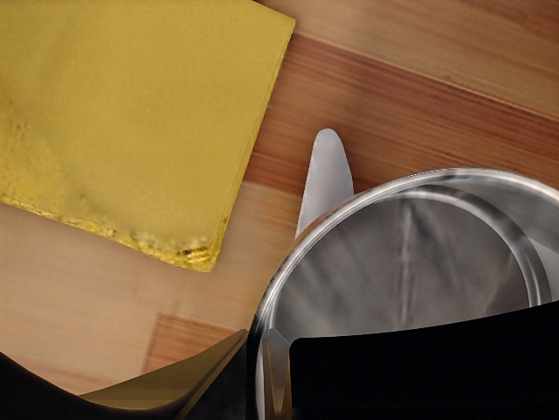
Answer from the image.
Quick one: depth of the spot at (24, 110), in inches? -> 6.2 inches
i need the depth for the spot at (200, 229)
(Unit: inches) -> 6.7 inches
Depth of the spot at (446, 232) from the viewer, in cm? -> 12.9 centimeters
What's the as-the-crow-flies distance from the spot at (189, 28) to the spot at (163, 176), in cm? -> 5.5 centimeters
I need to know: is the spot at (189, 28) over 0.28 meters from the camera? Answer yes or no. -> no
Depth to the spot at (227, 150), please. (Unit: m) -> 0.167 meters
